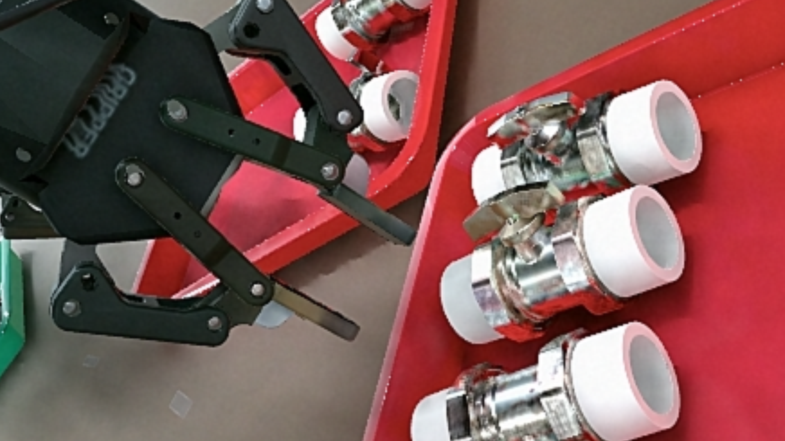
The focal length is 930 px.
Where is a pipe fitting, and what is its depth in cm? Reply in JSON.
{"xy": [629, 224], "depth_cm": 35.5}
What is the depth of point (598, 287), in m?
0.368
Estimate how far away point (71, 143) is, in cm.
30.0
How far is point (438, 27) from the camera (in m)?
0.586
